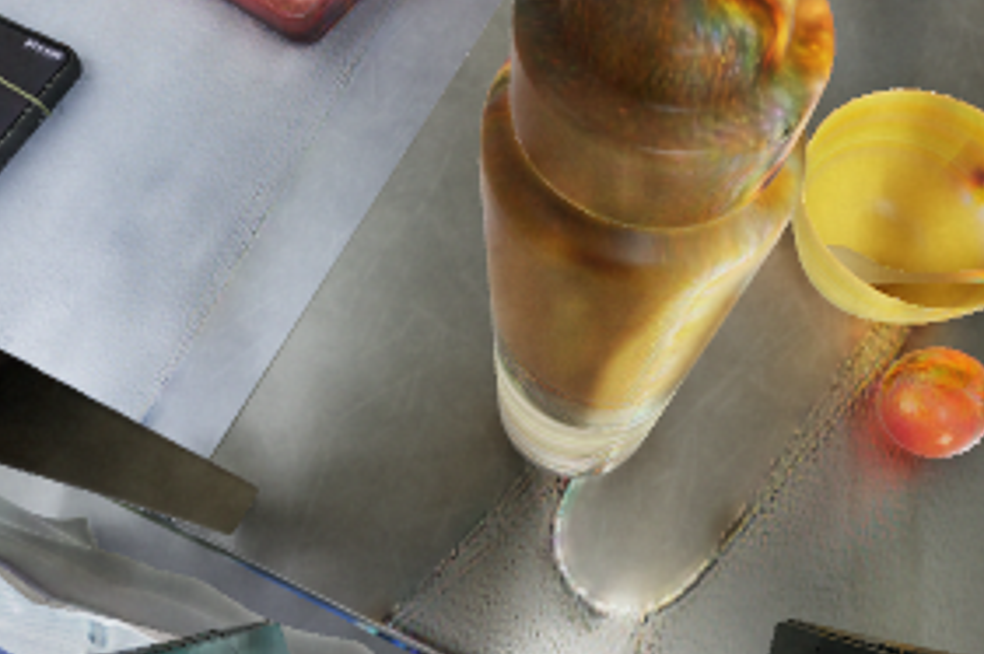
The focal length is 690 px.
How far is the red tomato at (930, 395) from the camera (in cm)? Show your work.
Actual span ≈ 4.7 cm
Edge pixels: (896, 362), (976, 441)
Span in the image = √((976 − 896)² + (441 − 362)²) = 112 px
Distance = focal length × actual span / span in the image = 690 × 4.7 / 112 = 29.0 cm
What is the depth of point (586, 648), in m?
0.302
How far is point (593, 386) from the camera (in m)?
0.196
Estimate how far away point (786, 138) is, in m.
0.117
